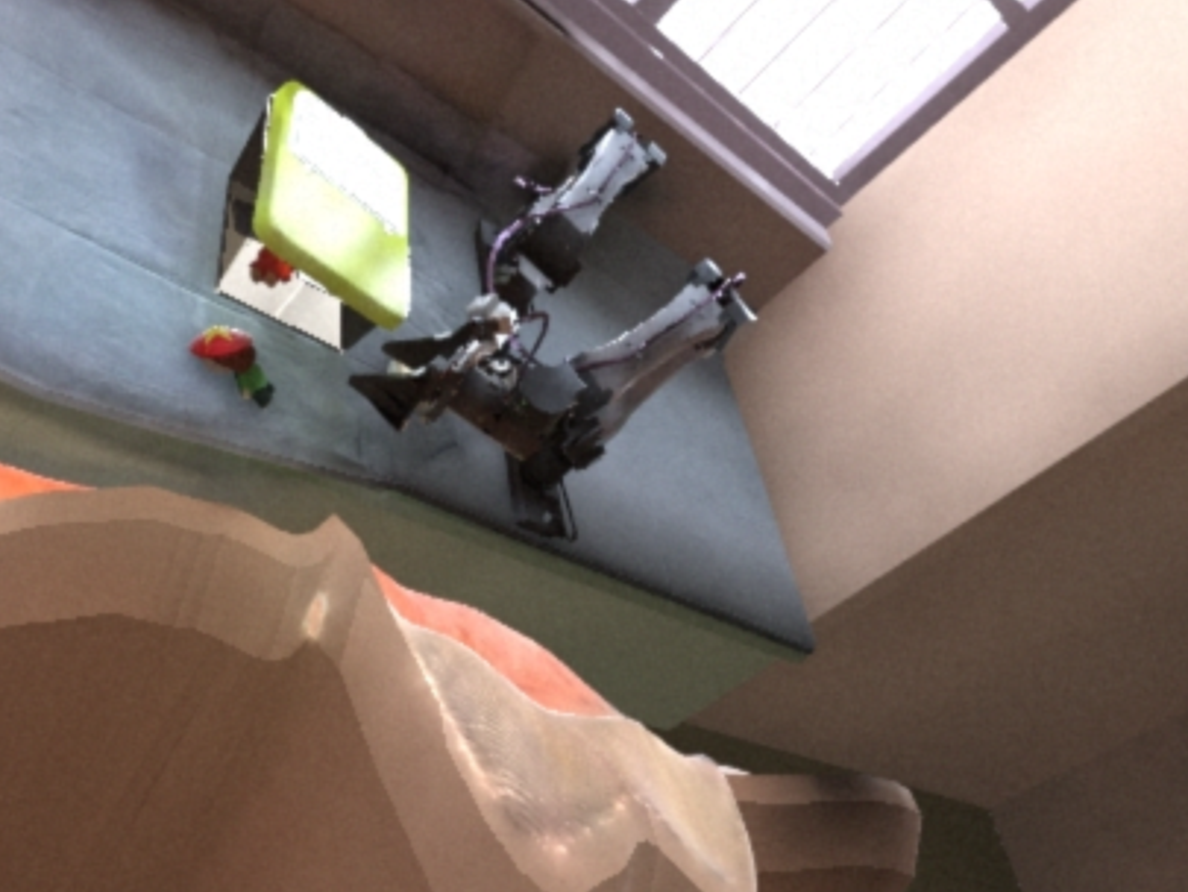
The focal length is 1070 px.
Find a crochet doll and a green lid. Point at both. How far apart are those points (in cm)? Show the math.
Crochet doll: at (233, 353), depth: about 119.5 cm
Green lid: at (312, 212), depth: about 127.1 cm
Difference across the image: about 18.9 cm
Depth difference = 127.1 - 119.5 = 7.6 cm
Total distance = sqrt(difference across the image^2 + depth difference^2) = sqrt(18.9^2 + 7.6^2) = 20.4 cm
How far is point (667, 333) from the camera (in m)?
1.26
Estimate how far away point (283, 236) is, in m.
1.20
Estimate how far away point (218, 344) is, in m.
1.19
